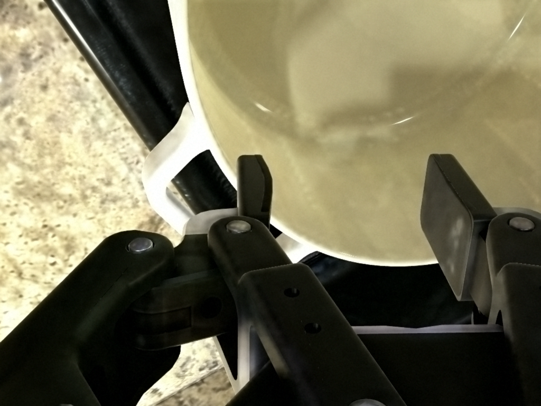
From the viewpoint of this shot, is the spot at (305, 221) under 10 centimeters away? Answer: No.
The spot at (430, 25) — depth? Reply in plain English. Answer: It's 35.4 centimeters away.
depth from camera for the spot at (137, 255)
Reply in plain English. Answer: Maybe 11.7 centimeters.
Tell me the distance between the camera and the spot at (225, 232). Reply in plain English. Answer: 12.5 centimeters from the camera.
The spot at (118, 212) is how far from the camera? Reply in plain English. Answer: About 44.3 centimeters.
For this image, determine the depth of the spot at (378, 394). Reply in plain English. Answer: Depth: 8.0 centimeters.
